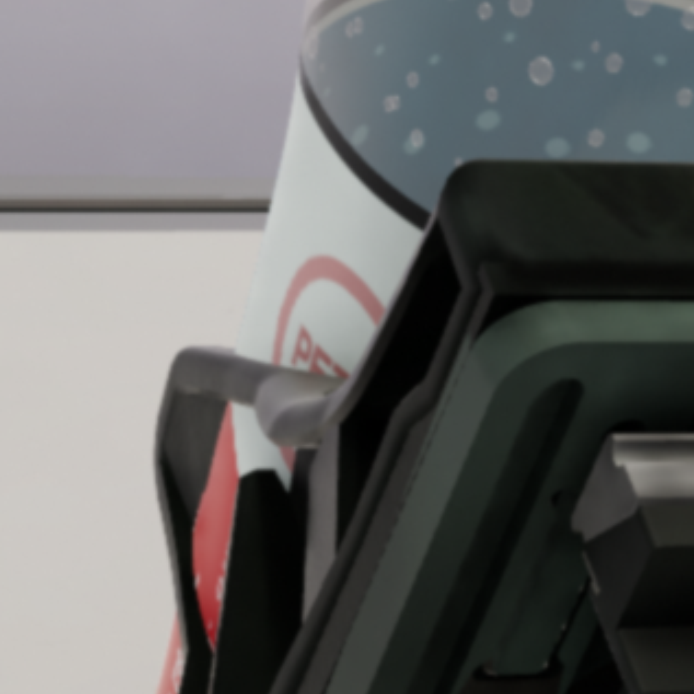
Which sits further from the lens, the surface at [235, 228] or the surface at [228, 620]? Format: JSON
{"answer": "surface at [235, 228]"}
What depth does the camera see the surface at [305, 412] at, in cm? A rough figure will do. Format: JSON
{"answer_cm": 36}
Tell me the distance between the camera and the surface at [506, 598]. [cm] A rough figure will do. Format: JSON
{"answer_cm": 32}
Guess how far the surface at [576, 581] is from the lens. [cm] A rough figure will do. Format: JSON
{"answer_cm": 32}
